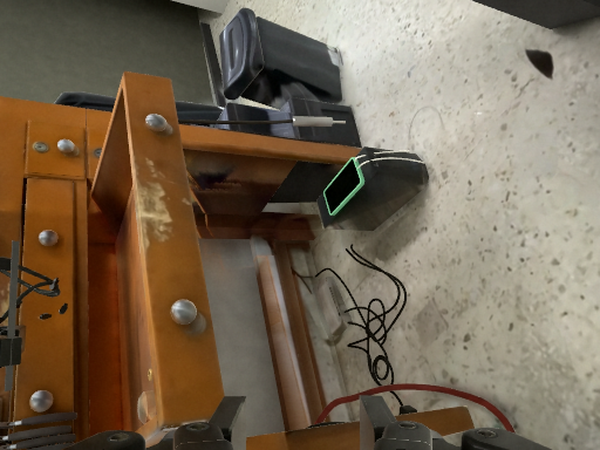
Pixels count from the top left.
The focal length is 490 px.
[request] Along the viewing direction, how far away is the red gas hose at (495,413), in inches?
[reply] Looks like 38.6 inches.
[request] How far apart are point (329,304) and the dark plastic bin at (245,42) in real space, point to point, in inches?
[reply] Just about 31.1 inches.
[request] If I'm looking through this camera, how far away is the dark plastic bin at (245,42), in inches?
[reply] Depth: 51.1 inches.
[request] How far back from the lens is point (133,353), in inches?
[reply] The camera is 34.5 inches from point (133,353).
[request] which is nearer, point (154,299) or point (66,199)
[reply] I'd say point (154,299).
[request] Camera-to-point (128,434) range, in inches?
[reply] Approximately 4.9 inches.
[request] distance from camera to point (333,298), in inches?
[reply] Maybe 59.0 inches.
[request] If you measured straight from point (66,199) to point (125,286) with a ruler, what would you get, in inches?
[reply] ~7.9 inches
